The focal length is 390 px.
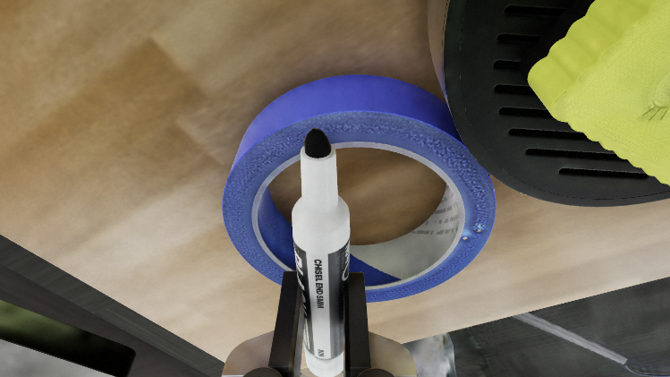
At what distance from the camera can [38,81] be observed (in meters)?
0.14

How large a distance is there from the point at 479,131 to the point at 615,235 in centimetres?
12.4

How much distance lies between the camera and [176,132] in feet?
0.50

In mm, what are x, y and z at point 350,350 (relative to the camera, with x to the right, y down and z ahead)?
(4, 44, 105)

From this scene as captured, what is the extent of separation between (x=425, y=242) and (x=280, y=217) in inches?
2.63

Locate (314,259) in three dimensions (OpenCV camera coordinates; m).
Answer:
(-0.006, 0.020, 0.110)

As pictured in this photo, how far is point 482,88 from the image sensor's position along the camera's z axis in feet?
0.33

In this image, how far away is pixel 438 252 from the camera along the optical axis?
0.531 feet

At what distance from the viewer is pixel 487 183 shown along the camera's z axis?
0.433ft

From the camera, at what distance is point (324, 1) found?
119 millimetres

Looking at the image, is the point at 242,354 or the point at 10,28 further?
the point at 10,28

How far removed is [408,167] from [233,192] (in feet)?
0.23

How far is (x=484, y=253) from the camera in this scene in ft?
0.64

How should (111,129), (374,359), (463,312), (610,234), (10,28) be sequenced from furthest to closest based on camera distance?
(463,312)
(610,234)
(111,129)
(10,28)
(374,359)

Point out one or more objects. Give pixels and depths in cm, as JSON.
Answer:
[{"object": "drip tray grate", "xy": [485, 102], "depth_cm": 10.5}, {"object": "white marker", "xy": [313, 253], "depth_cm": 10.9}]

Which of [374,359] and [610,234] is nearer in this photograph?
[374,359]

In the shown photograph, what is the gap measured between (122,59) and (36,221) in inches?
4.39

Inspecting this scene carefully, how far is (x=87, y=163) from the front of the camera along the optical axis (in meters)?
0.17
